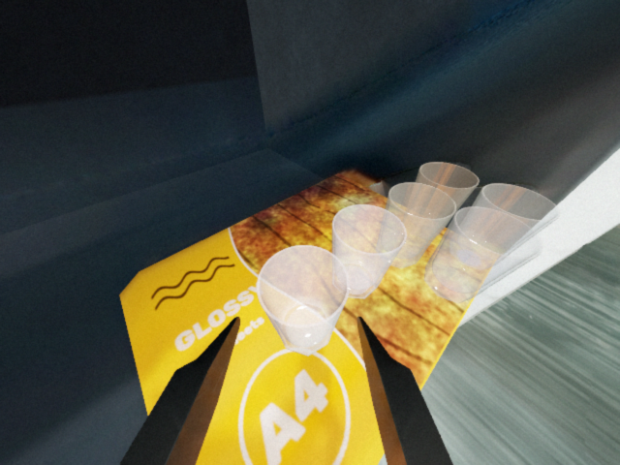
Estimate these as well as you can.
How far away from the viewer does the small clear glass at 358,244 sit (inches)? 7.3in
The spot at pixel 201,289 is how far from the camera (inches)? 7.2in
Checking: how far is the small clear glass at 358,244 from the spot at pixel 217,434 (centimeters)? 16.1cm
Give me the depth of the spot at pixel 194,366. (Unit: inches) 3.0in
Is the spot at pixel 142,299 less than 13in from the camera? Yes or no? Yes
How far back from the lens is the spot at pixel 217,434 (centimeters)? 11.7cm
